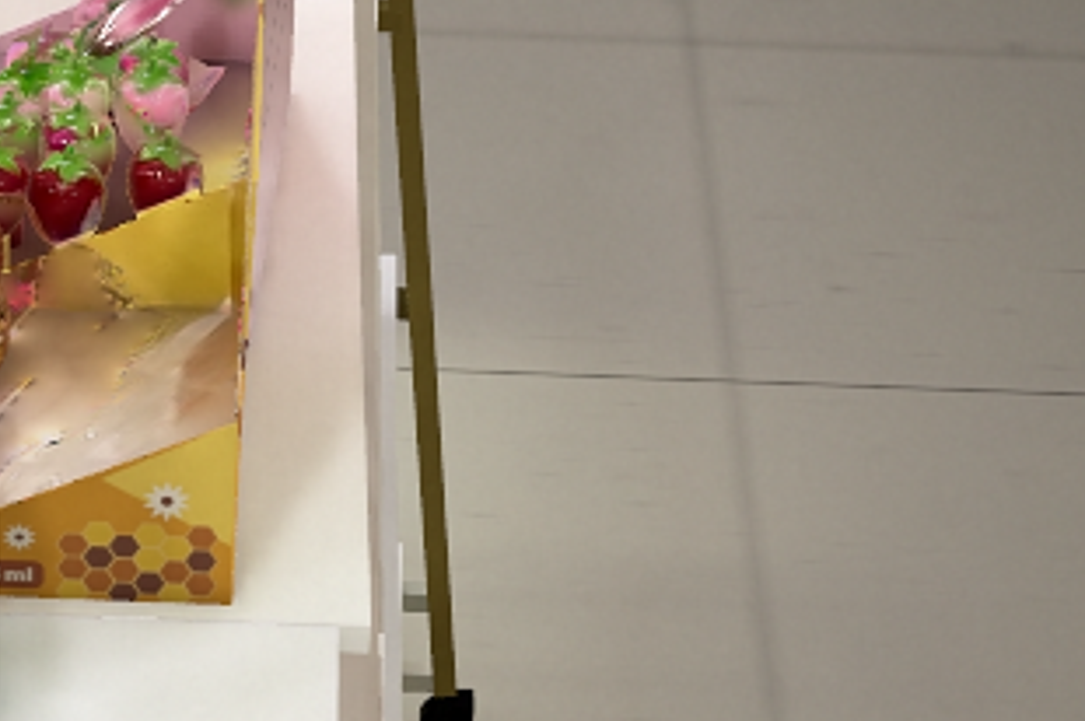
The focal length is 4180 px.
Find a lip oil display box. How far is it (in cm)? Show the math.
Position in the image: (85, 379)
Edges: (21, 264), (251, 278)
Size in the image = √((251 - 21)² + (278 - 264)²) = 230 px
Physical size ≈ 10.2 cm
Distance = focal length · physical size / size in the image = 4180 · 10.2 / 230 = 185.4 cm
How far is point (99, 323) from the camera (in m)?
1.850
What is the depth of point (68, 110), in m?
1.866
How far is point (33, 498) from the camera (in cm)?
169.8
